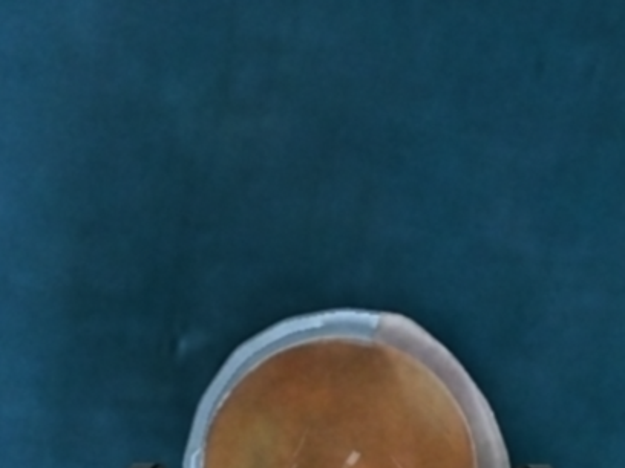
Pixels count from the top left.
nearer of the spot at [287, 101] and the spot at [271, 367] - the spot at [271, 367]
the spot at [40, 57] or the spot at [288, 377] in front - the spot at [288, 377]
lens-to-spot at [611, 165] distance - 16.5 cm
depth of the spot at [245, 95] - 17.0 cm
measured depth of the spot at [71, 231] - 17.3 cm
